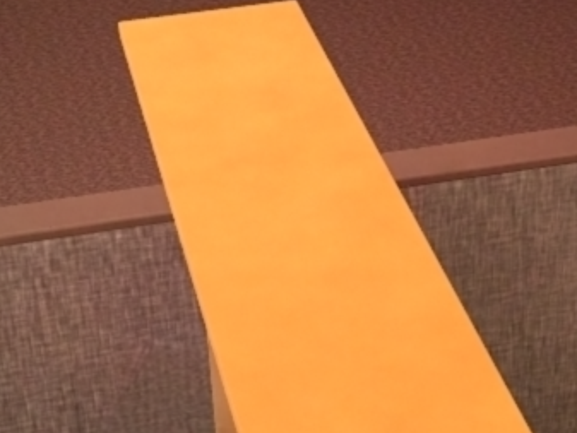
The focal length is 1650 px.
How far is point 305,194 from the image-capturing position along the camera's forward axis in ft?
2.720

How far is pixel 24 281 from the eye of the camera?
1217 mm

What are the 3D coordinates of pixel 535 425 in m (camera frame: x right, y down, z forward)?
(0.208, 0.177, 1.389)

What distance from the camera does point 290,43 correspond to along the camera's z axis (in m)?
0.984

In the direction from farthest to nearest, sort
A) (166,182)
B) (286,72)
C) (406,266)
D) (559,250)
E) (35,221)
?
(559,250), (35,221), (286,72), (166,182), (406,266)

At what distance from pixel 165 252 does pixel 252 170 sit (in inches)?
15.22

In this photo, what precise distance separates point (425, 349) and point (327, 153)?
0.184 m

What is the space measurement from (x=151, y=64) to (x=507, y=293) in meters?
0.455

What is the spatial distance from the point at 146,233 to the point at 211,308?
48.0 centimetres

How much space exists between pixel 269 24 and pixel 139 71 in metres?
0.095

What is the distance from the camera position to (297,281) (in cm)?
76.0

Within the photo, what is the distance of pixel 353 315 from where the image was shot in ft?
2.408

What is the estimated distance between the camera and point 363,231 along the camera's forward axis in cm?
79.5

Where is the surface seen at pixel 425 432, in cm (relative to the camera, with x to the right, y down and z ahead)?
(5.5, 8.7, 66.0)

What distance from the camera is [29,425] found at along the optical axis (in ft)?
4.205

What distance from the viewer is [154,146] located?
2.896ft

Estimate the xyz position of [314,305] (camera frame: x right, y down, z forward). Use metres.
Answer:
(0.012, 0.040, 0.743)

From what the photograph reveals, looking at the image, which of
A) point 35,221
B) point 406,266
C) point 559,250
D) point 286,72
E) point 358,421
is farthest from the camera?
point 559,250

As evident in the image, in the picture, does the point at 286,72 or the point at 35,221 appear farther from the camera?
the point at 35,221

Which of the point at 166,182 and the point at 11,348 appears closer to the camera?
the point at 166,182

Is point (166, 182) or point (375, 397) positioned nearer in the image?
point (375, 397)

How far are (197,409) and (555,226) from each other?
12.50 inches

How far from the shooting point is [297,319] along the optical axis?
0.734 m
